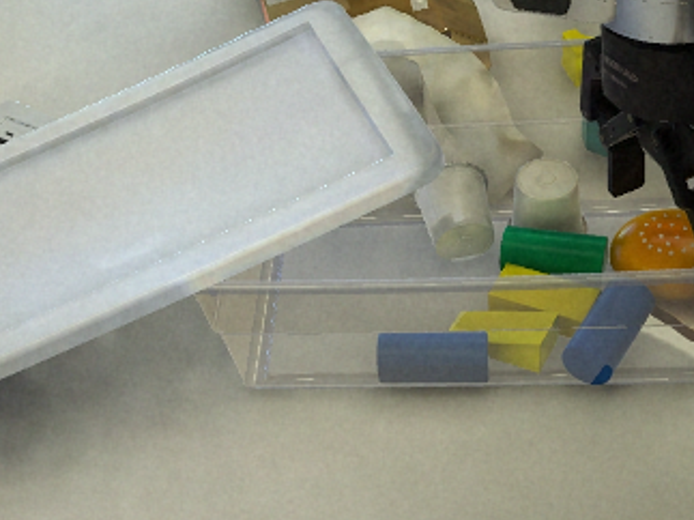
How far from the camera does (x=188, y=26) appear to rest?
1076 mm

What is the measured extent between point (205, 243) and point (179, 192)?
0.06 metres

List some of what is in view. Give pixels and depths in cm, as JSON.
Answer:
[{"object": "green cylinder", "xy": [544, 250], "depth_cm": 80.7}]

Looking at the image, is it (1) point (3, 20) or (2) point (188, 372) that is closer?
(2) point (188, 372)

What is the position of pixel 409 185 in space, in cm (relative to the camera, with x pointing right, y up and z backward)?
(3.2, 3.8, -69.6)

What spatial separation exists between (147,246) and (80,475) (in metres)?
0.14

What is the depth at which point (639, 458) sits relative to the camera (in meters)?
0.73

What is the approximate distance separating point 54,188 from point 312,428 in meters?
0.21

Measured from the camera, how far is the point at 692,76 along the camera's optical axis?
0.66m

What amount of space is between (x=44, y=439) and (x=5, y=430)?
0.03 meters

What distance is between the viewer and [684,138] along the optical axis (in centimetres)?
69.8

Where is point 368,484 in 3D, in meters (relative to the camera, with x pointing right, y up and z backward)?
(0.012, -0.124, -0.734)

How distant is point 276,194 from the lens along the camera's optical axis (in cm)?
71.9

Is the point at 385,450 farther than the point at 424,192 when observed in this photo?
No

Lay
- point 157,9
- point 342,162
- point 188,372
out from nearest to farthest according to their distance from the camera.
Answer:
1. point 342,162
2. point 188,372
3. point 157,9

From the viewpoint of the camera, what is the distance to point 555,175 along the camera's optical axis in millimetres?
825

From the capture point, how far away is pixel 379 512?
28.35 inches

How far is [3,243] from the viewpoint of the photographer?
759 mm
